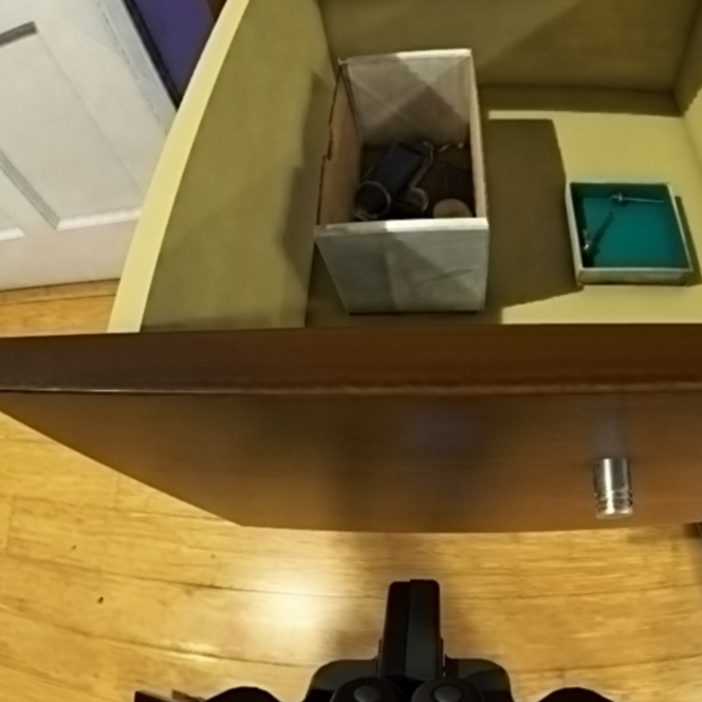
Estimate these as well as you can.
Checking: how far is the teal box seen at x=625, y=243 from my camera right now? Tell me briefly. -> The camera is 33.6 centimetres from the teal box seen at x=625, y=243.
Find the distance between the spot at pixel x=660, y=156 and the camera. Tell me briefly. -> Looks like 36.3 centimetres.
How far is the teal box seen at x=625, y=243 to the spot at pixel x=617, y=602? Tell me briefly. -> Around 82.1 centimetres, point to point.
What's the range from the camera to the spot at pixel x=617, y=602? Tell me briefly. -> About 89.6 centimetres from the camera.
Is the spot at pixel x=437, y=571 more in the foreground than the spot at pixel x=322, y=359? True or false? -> false
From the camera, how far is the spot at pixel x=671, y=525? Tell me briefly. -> 92.9 centimetres or so.
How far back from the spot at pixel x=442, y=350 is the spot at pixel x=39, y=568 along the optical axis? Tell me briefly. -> Around 101.5 centimetres, I think.
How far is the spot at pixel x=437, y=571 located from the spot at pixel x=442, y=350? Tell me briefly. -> approx 96.9 centimetres
